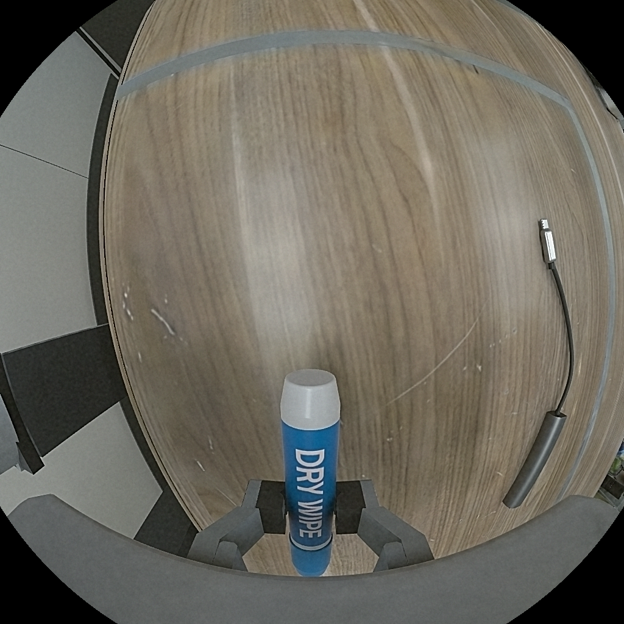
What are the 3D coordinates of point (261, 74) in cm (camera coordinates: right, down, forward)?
(-3.3, -15.2, 11.0)

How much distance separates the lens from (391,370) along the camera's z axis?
13.4cm

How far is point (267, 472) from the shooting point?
143 mm

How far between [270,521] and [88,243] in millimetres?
1373

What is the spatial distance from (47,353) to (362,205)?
421 mm

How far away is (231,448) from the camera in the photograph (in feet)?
0.459

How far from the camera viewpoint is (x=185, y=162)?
117 mm

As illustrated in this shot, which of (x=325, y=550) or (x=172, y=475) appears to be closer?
(x=325, y=550)

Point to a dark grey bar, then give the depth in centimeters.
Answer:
[523,484], 14.1 centimeters

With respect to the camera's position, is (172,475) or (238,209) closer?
(238,209)

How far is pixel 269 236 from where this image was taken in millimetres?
124

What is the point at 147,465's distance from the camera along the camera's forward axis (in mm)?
998

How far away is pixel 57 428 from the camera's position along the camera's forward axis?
196 millimetres

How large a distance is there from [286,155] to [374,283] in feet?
0.276

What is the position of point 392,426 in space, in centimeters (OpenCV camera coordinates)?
(4.9, 7.0, 13.9)

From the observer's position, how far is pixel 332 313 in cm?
13.0

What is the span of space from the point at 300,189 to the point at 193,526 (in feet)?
2.366
